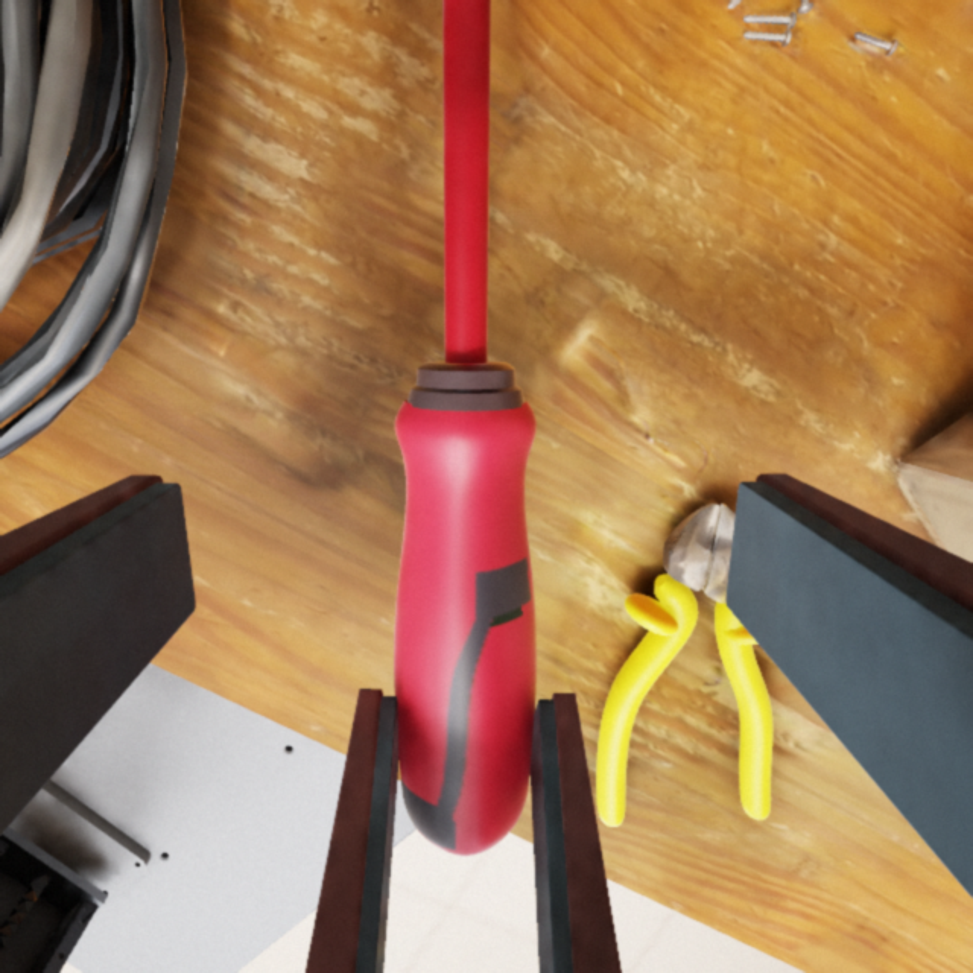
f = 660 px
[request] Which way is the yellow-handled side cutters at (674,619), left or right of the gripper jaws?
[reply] Right, I think.
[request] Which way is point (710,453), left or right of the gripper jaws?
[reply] Right, I think.
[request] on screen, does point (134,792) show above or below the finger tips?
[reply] Point (134,792) appears below the finger tips in the 2D image.
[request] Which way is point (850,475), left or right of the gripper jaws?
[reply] Right, I think.
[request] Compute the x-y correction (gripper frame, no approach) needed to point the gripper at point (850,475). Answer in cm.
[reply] Move 16.3 cm right and 3.9 cm down.
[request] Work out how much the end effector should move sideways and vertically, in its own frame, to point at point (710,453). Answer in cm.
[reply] Move the gripper 10.2 cm right and 2.9 cm down.
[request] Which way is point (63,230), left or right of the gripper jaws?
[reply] Left, I think.
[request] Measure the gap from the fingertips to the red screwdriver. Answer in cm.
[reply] Distance is 1.4 cm.
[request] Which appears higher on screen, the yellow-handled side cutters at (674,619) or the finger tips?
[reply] The finger tips are higher in the image.
